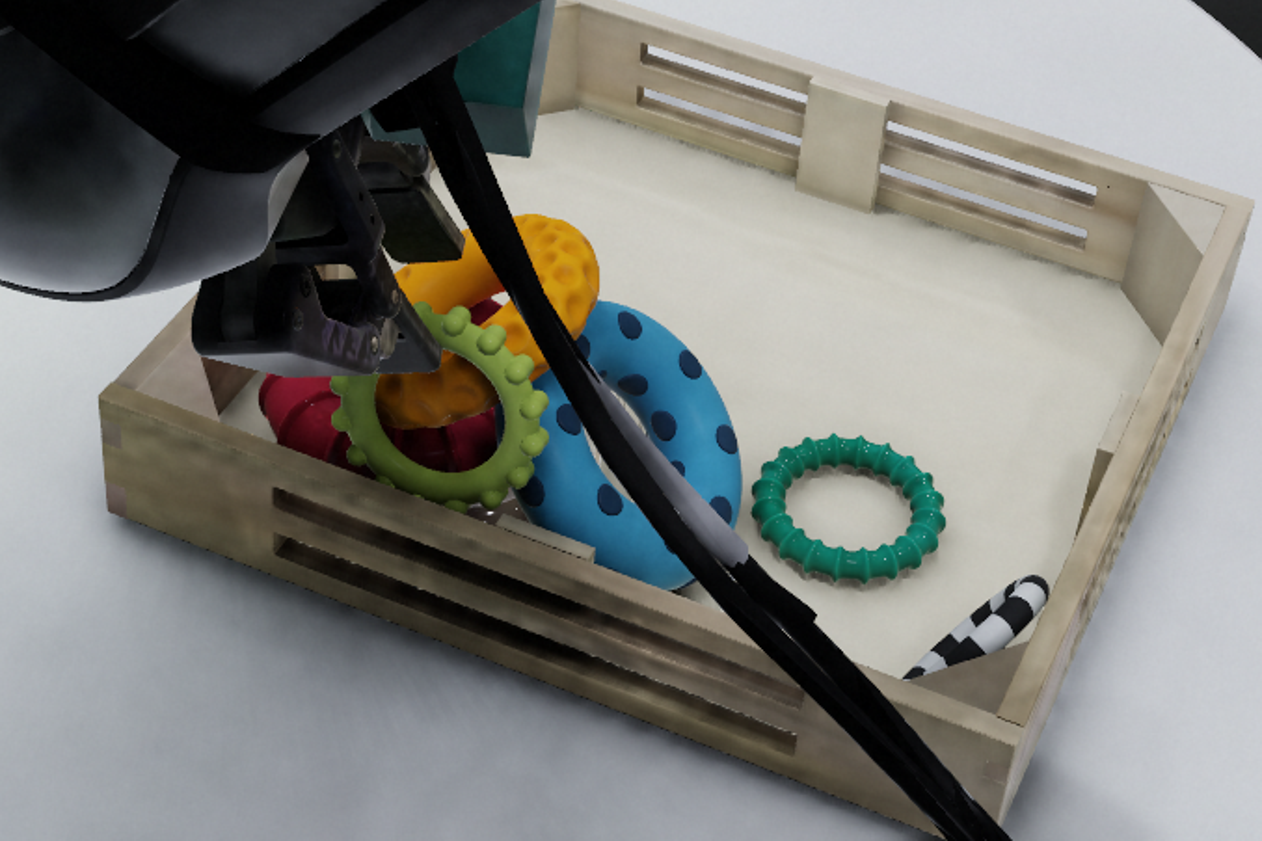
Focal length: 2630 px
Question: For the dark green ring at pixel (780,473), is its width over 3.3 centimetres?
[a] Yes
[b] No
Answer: a

